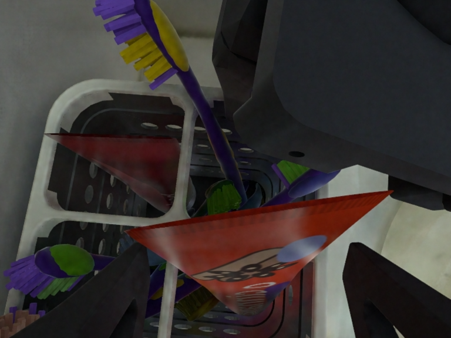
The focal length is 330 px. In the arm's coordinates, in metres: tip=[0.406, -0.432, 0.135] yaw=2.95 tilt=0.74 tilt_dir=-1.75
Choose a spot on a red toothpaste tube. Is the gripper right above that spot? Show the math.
Red toothpaste tube: at (131, 159)
Where the gripper would land: (242, 254)
Offset right in the picture ≈ -0.046 m
Offset up in the picture ≈ 0.039 m
Picture right, in the arm's axes = (cos(yaw), sin(yaw)) = (cos(2.95), sin(2.95)) = (-0.982, 0.190)
Picture up, in the arm's axes = (-sin(yaw), cos(yaw)) = (-0.190, -0.982)
Move = offset right * picture right + offset up * picture up = -0.046 * (-0.982, 0.190) + 0.039 * (-0.190, -0.982) = (0.038, -0.047) m
New position = tip + move = (0.406, -0.432) + (0.038, -0.047) = (0.444, -0.479) m
Length of the move = sqrt(0.038^2 + (-0.047)^2) = 0.060 m
Lined up (within 0.02 m)? 0.060 >= 0.02, so no
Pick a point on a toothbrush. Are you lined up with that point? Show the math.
Toothbrush: at (32, 273)
Where the gripper would land: (242, 254)
Offset right in the picture ≈ -0.073 m
Offset up in the picture ≈ -0.006 m
Picture right, in the arm's axes = (cos(yaw), sin(yaw)) = (cos(2.95), sin(2.95)) = (-0.982, 0.190)
Picture up, in the arm's axes = (-sin(yaw), cos(yaw)) = (-0.190, -0.982)
Move = offset right * picture right + offset up * picture up = -0.073 * (-0.982, 0.190) + (-0.006) * (-0.190, -0.982) = (0.073, -0.008) m
New position = tip + move = (0.406, -0.432) + (0.073, -0.008) = (0.479, -0.440) m
Length of the move = sqrt(0.073^2 + (-0.008)^2) = 0.073 m
Lined up (within 0.02 m)? 0.073 >= 0.02, so no
